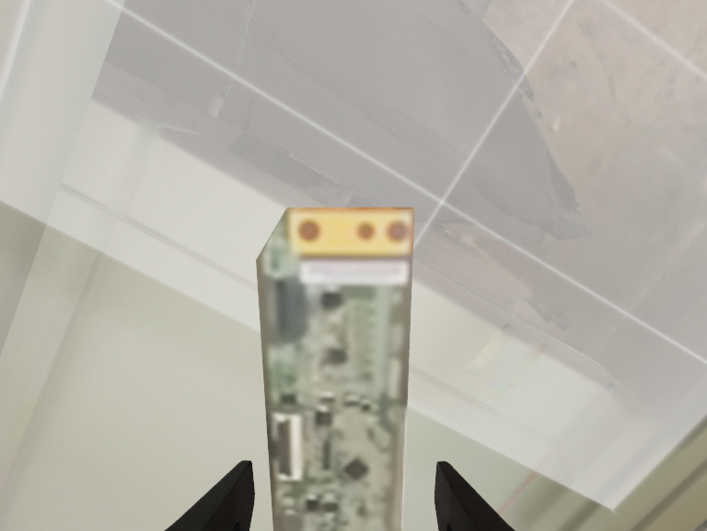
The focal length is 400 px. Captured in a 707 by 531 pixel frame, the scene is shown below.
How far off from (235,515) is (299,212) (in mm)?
75

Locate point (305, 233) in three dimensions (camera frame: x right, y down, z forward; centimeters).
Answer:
(-1.2, -0.8, 9.7)

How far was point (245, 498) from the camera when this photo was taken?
0.11 meters

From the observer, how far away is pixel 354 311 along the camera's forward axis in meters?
0.10

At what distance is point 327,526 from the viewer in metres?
0.12

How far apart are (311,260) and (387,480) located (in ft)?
0.23

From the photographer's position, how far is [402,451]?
116 millimetres

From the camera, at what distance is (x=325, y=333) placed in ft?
0.34

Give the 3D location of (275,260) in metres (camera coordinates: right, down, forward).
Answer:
(-0.019, -0.001, 0.099)

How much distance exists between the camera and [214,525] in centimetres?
8.4

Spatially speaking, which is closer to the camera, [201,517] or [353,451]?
[201,517]

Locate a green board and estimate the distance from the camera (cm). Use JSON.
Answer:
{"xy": [319, 444], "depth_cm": 11.5}

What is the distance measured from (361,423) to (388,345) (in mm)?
26

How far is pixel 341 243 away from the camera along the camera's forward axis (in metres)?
0.10

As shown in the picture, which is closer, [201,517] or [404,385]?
[201,517]

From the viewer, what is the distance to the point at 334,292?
10.2cm
